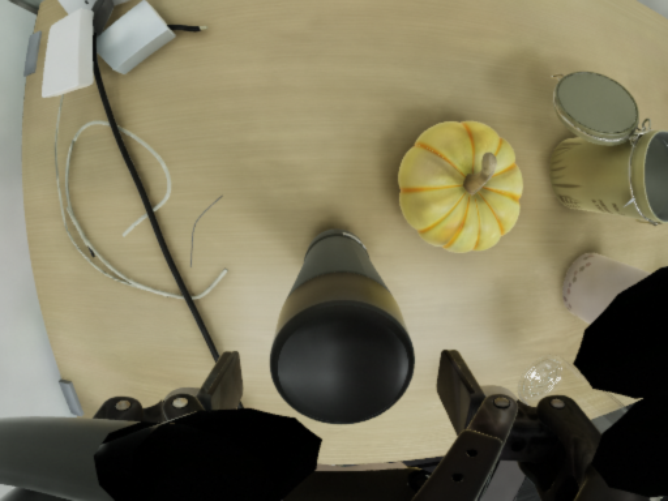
How far are the pincers' tips from the white box near (129, 41) in mm? Leave out the unit.
401
How far do the arm's fingertips sit from the black cable near (114, 128) in mm? Leave out the unit.
361
Measured only along the gripper's pointing direction, how far away from the fingertips is the point at (208, 266) in mm? Leave out the unit.
219
Identify whether the point at (208, 266) is left or right of the gripper in the image.
left
